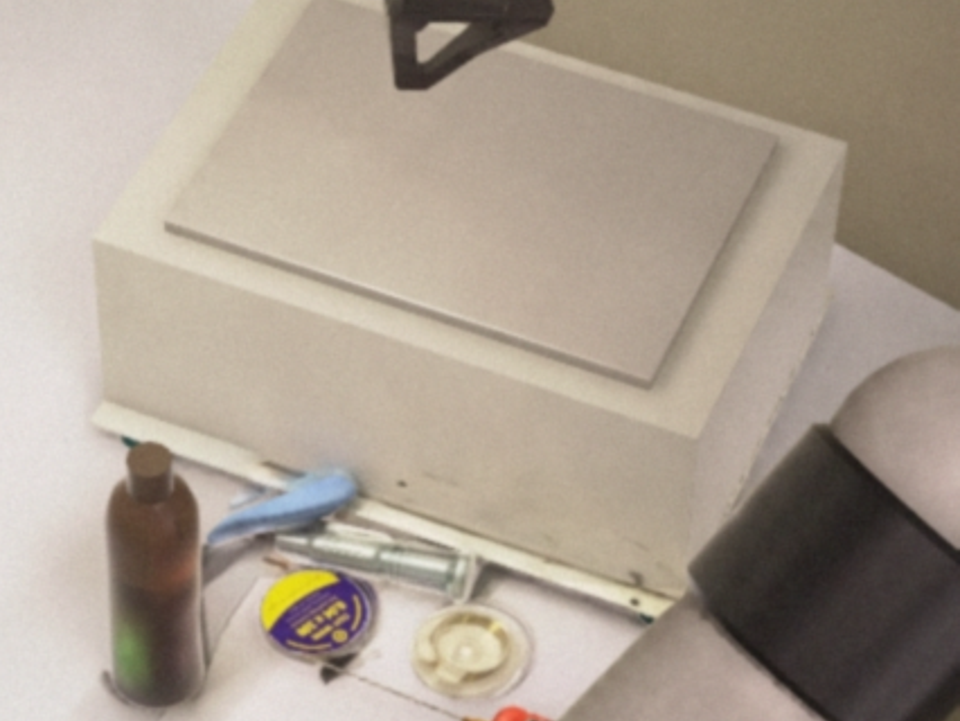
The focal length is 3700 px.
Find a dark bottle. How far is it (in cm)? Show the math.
Position in the image: (163, 593)
Endpoints: (106, 575), (200, 573)
Size in the image = √((200 − 106)² + (575 − 573)²) = 94 px
Actual size ≈ 4.1 cm
Depth = focal length × actual size / size in the image = 3700 × 4.1 / 94 = 161.4 cm
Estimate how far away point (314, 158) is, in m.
1.730
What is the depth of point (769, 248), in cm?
170.6
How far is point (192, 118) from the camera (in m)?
1.758
